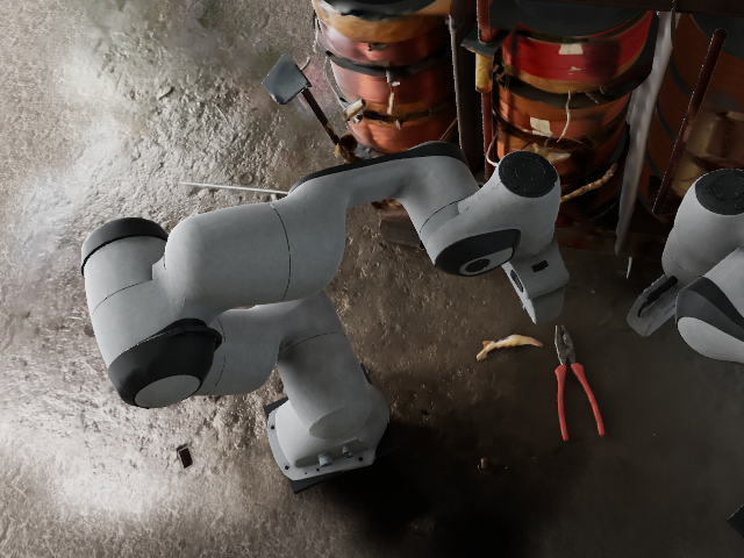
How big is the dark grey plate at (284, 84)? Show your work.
True size ≈ 5.5 cm
Edges: (268, 92), (299, 69)
Size in pixels = √((299 − 268)² + (92 − 69)²) = 39 px
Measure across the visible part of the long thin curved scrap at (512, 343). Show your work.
True size ≈ 10.1 cm
Edges: (480, 351), (533, 338)
Size in pixels = √((533 − 480)² + (351 − 338)²) = 55 px
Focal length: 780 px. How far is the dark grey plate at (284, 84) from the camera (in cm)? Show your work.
Depth = focal length × true size ÷ size in pixels = 780 × 5.5 ÷ 39 = 110.0 cm
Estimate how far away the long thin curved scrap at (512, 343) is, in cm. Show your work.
Depth = focal length × true size ÷ size in pixels = 780 × 10.1 ÷ 55 = 143.2 cm
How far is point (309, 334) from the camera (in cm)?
107.4
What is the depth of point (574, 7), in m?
0.973
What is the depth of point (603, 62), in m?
1.034
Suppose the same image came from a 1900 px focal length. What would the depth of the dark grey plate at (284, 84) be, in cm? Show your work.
Depth = focal length × true size ÷ size in pixels = 1900 × 5.5 ÷ 39 = 267.9 cm
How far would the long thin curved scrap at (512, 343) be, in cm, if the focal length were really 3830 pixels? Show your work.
Depth = focal length × true size ÷ size in pixels = 3830 × 10.1 ÷ 55 = 703.3 cm
